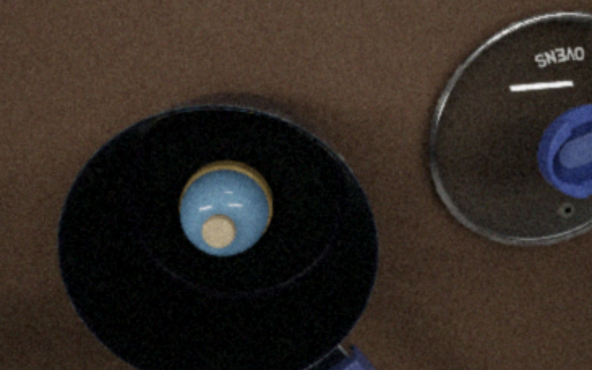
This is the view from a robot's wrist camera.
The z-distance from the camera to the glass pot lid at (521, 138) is 25.0 cm.
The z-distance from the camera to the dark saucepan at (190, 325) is 27.4 cm.
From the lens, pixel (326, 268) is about 28.8 cm away.
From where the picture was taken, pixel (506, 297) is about 32.7 cm away.
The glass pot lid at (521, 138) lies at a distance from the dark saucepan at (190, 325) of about 25.6 cm.
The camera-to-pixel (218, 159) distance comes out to 26.9 cm.
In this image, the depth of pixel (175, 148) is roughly 26.5 cm.
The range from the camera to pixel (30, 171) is 27.2 cm.
